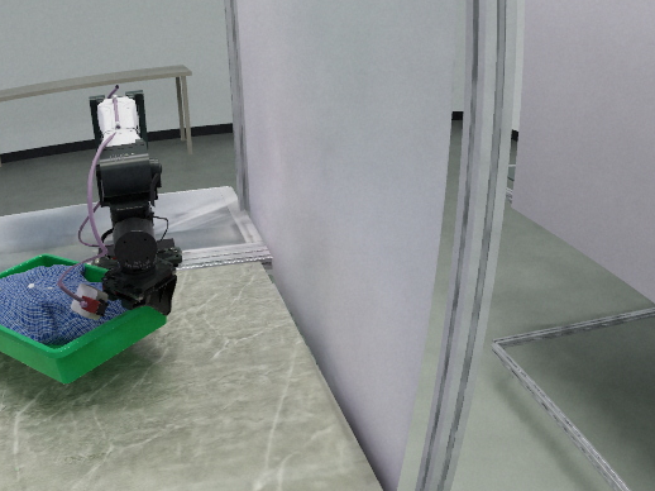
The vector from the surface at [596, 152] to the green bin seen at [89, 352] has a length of 1.32 metres.
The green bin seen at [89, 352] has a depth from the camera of 0.80 metres.
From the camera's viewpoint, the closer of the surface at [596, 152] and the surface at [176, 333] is the surface at [176, 333].
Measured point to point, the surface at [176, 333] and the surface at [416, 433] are 1.15 metres apart.
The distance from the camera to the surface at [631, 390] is 2.14 metres.
